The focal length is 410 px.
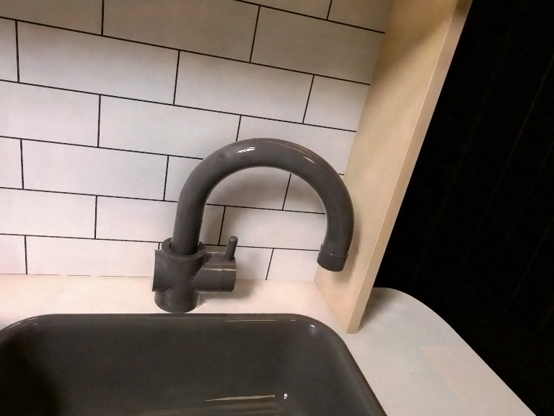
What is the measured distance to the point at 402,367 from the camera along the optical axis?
0.303m

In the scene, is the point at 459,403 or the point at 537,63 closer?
the point at 459,403

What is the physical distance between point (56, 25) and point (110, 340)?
0.209 metres

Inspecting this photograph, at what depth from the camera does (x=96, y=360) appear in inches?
11.00

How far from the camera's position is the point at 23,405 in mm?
258

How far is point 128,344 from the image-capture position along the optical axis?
0.284 metres

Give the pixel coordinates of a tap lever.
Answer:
(226, 288)

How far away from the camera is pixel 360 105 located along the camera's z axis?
322 millimetres

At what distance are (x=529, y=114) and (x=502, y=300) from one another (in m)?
0.612

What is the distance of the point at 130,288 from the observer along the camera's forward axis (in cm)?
32.0

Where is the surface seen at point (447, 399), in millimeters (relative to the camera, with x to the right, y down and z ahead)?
(116, 130, 283)

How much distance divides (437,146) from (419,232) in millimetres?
275

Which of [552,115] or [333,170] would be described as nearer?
[333,170]

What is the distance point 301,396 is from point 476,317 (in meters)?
1.322

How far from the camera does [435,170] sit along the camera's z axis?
48.75 inches

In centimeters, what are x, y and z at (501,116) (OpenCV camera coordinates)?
(65.0, -26.5, 121.7)

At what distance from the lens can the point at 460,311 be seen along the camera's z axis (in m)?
1.453

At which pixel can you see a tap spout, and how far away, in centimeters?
(198,187), 27.3 centimeters

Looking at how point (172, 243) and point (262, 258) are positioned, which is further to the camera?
point (262, 258)
